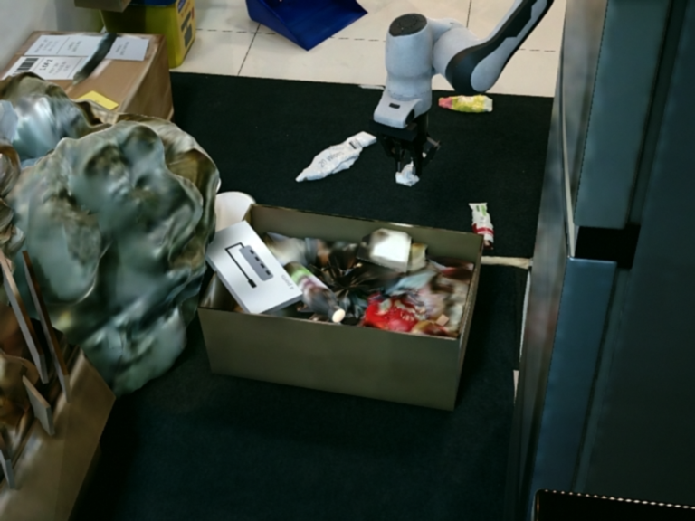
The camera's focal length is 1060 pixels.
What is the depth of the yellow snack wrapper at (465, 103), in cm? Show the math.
Physical size ≈ 13.6 cm
Edge pixels: (439, 103), (492, 103)
Apparent size = 492 - 439 = 53 px
Distance from the camera = focal length · physical size / apparent size = 1060 · 13.6 / 53 = 272.0 cm
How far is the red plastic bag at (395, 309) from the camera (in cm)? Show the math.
Physical size ≈ 11.3 cm
Edge pixels: (368, 306), (426, 314)
Apparent size = √((426 - 368)² + (314 - 306)²) = 59 px
Distance from the camera = focal length · physical size / apparent size = 1060 · 11.3 / 59 = 203.0 cm
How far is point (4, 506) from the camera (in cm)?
148.4
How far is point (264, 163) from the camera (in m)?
2.600
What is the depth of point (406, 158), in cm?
260.0
